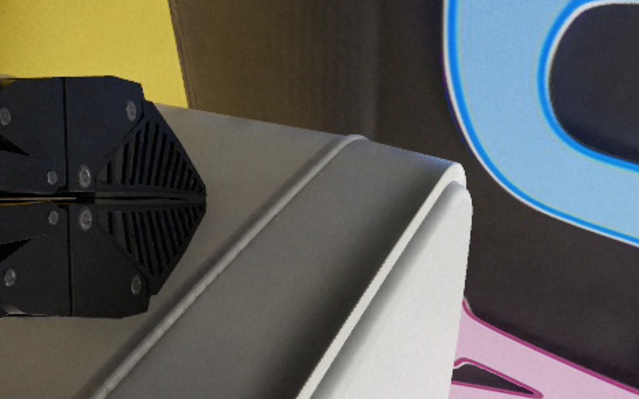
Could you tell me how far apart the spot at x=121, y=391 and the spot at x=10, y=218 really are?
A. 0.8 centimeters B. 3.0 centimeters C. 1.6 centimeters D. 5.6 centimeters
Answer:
D
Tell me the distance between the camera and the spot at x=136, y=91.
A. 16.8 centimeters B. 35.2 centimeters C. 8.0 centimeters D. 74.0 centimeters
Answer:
A
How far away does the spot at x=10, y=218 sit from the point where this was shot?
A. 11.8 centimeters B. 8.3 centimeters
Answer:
A
